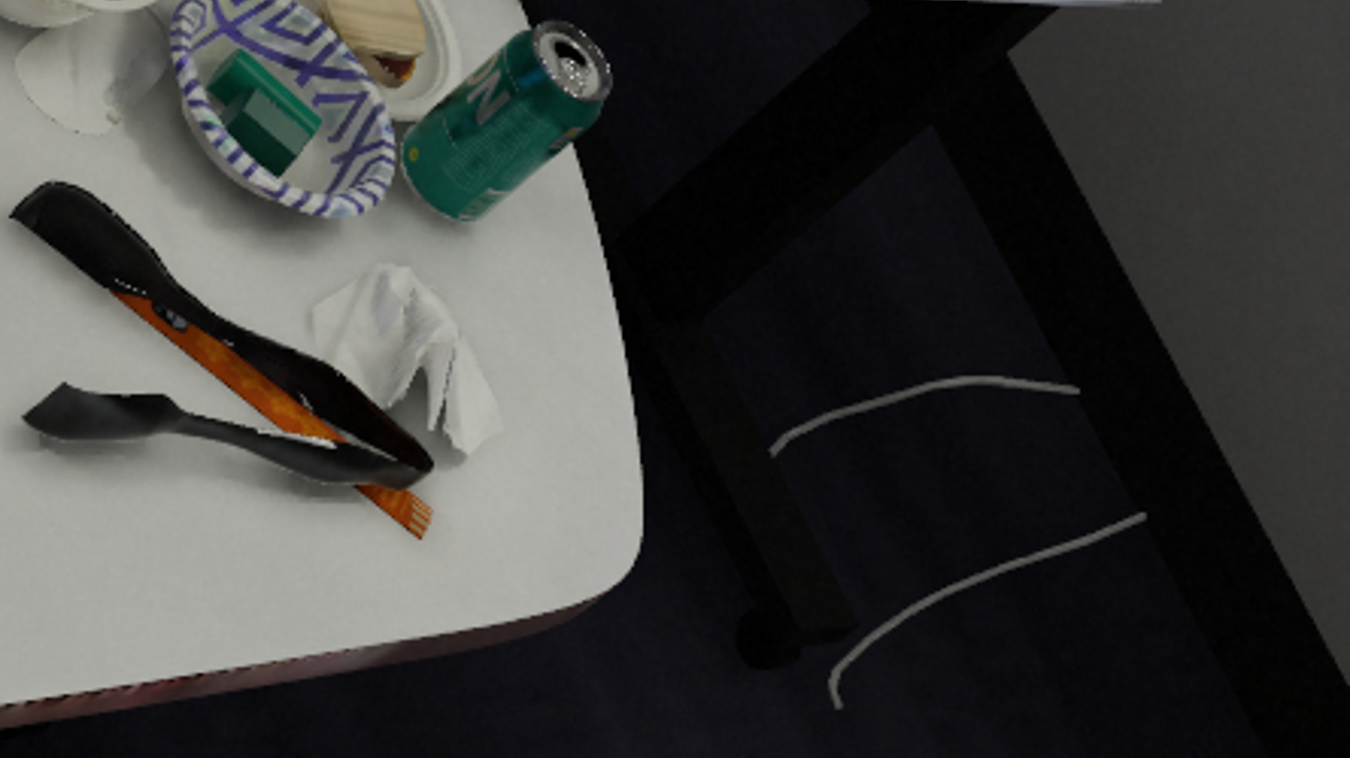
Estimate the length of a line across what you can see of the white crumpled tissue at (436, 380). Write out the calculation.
Actual span ≈ 11.4 cm
Edge pixels: (344, 288), (492, 436)
Apparent span = √((492 − 344)² + (436 − 288)²) = 209 px
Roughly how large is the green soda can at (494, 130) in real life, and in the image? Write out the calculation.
Actual span ≈ 13.0 cm
Edge pixels: (418, 199), (594, 43)
Apparent span = √((594 − 418)² + (199 − 43)²) = 235 px
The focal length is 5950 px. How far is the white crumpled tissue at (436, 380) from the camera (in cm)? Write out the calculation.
Depth = focal length × actual span ÷ apparent span = 5950 × 11.4 ÷ 209 = 324.5 cm
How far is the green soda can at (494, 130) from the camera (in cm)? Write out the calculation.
Depth = focal length × actual span ÷ apparent span = 5950 × 13.0 ÷ 235 = 329.1 cm
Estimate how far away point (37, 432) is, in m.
2.983
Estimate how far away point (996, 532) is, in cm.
486.6
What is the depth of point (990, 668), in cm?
475.0
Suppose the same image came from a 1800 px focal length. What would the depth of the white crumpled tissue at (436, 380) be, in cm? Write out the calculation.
Depth = focal length × actual span ÷ apparent span = 1800 × 11.4 ÷ 209 = 98.2 cm
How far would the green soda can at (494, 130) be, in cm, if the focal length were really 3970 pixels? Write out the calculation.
Depth = focal length × actual span ÷ apparent span = 3970 × 13.0 ÷ 235 = 219.6 cm
